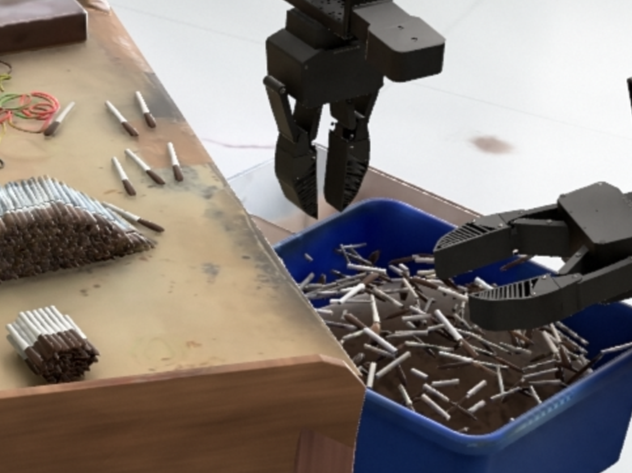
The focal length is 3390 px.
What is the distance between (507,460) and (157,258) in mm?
326

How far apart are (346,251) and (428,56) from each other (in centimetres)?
47.9

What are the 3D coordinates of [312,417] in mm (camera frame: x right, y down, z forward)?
(-3, 137, 2558)

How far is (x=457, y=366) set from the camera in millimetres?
2839

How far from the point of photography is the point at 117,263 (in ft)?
8.917

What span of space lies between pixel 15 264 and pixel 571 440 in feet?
1.624

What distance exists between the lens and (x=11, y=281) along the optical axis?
8.802ft

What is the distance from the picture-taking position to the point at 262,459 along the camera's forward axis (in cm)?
256.7

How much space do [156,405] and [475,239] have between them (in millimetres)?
265

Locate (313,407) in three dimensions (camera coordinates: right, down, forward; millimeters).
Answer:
(-2, 128, 2552)

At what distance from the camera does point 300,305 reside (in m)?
2.670

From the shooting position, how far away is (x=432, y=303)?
2.946 metres

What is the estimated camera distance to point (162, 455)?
253.3 centimetres

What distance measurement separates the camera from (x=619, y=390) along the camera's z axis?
112.17 inches

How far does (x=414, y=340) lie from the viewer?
9.400 ft

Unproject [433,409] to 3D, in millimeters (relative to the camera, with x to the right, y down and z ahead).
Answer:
(98, 145, 2836)
